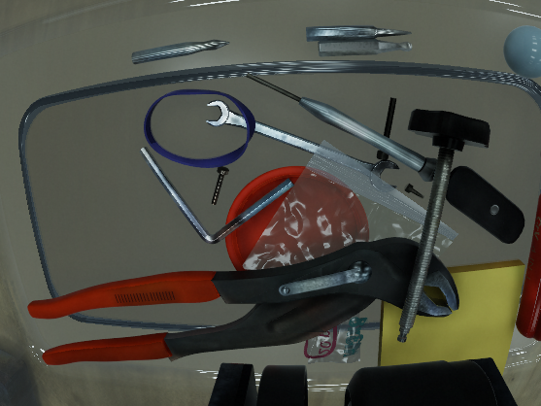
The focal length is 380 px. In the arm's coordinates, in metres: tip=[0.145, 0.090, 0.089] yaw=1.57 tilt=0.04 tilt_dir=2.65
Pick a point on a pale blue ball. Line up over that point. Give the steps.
Pale blue ball: pixel (535, 52)
Spot straight below the gripper: (336, 261)
Error right in the image ~ 0.082 m
Error up in the image ~ 0.091 m
Image right, in the arm's axes = (cos(yaw), sin(yaw)) = (cos(1.57), sin(1.57)) = (0.001, 1.000)
Image up, in the arm's axes = (-sin(yaw), cos(yaw)) = (-1.000, 0.001)
Move = error right * image right + error up * image up = 0.082 * (0.001, 1.000) + 0.091 * (-1.000, 0.001) = (-0.091, 0.082) m
New position = tip + move = (0.145, 0.090) + (-0.091, 0.082) = (0.054, 0.172) m
Distance to move = sqrt((-0.091)**2 + 0.082**2) = 0.122 m
Already lined up (within 0.02 m)? 0.122 >= 0.02, so no
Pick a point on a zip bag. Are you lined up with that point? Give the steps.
Zip bag: pixel (300, 229)
Spot straight below the gripper: (336, 261)
Error right in the image ~ -0.015 m
Error up in the image ~ 0.011 m
Image right, in the arm's axes = (cos(yaw), sin(yaw)) = (cos(1.57), sin(1.57)) = (0.001, 1.000)
Image up, in the arm's axes = (-sin(yaw), cos(yaw)) = (-1.000, 0.001)
Move = error right * image right + error up * image up = -0.015 * (0.001, 1.000) + 0.011 * (-1.000, 0.001) = (-0.011, -0.015) m
New position = tip + move = (0.145, 0.090) + (-0.011, -0.015) = (0.134, 0.075) m
Distance to move = sqrt((-0.011)**2 + (-0.015)**2) = 0.019 m
Lined up (within 0.02 m)? 0.019 < 0.02, so yes
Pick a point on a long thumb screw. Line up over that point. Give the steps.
Long thumb screw: pixel (452, 139)
Spot straight below the gripper: (336, 261)
Error right in the image ~ 0.045 m
Error up in the image ~ 0.052 m
Image right, in the arm's axes = (cos(yaw), sin(yaw)) = (cos(1.57), sin(1.57)) = (0.001, 1.000)
Image up, in the arm's axes = (-sin(yaw), cos(yaw)) = (-1.000, 0.001)
Move = error right * image right + error up * image up = 0.045 * (0.001, 1.000) + 0.052 * (-1.000, 0.001) = (-0.052, 0.045) m
New position = tip + move = (0.145, 0.090) + (-0.052, 0.045) = (0.093, 0.135) m
Distance to move = sqrt((-0.052)**2 + 0.045**2) = 0.069 m
Already lined up (within 0.02 m)? 0.069 >= 0.02, so no
